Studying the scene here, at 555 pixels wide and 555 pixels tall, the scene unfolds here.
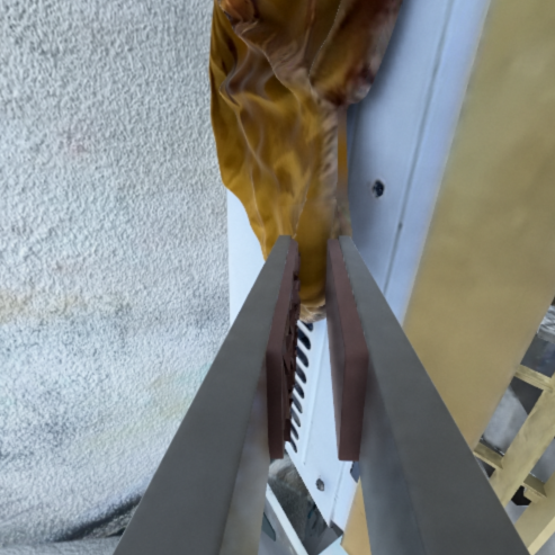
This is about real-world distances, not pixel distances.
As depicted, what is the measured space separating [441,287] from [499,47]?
0.059 metres

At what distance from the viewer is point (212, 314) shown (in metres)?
1.163

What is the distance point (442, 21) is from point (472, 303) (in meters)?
0.072

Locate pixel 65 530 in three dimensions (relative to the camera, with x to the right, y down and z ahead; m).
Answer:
(-0.730, 0.883, 1.221)

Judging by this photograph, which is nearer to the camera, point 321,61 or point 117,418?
point 321,61

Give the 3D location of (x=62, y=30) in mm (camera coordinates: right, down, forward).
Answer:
(-445, -517, 709)

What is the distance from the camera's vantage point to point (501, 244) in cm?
7.6

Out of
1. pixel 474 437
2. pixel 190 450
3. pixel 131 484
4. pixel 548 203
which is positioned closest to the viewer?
pixel 190 450

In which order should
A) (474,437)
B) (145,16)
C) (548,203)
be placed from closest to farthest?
(548,203) → (474,437) → (145,16)

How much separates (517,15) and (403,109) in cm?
3.3

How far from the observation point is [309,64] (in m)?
0.106

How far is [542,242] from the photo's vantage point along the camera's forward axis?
69 millimetres

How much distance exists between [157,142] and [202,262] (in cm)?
37.0

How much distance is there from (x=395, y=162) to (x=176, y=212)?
36.97 inches

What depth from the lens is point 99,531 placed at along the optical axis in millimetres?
1299

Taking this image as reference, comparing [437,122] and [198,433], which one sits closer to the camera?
[198,433]

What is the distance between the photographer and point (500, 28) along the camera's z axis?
0.214ft

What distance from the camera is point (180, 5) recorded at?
78.0 centimetres

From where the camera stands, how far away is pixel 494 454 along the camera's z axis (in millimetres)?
103

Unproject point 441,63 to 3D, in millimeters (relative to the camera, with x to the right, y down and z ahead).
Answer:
(42, -55, 79)

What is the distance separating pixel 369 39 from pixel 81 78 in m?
0.891

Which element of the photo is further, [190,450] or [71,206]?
[71,206]

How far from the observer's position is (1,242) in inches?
31.76
